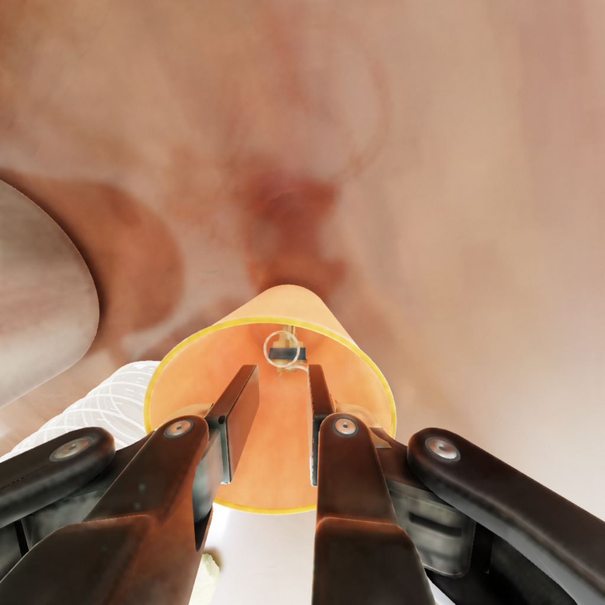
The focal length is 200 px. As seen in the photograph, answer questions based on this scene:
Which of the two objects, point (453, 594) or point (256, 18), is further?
point (256, 18)

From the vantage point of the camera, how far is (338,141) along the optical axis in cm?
10.9

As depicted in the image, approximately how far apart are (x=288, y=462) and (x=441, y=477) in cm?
7.2

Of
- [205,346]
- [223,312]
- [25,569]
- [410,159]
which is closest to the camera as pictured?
[25,569]

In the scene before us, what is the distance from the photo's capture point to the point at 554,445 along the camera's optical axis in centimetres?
18.0

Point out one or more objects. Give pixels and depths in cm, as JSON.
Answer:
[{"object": "keys", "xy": [292, 354], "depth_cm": 12.7}]

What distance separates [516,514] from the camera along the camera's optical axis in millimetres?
30

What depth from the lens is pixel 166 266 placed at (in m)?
0.130

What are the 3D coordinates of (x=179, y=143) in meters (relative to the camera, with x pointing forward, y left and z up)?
(0.109, 0.066, 0.085)

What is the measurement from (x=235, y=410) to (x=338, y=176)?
12.3 cm

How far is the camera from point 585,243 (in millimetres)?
126

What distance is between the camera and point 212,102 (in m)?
0.104

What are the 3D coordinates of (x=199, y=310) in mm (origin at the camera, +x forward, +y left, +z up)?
(140, 71, -5)

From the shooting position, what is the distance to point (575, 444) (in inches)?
7.07

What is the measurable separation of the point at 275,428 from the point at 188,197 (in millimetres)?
135

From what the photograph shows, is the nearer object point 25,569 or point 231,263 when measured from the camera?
point 25,569

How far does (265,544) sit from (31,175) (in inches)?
14.97

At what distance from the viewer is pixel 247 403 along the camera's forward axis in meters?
0.074
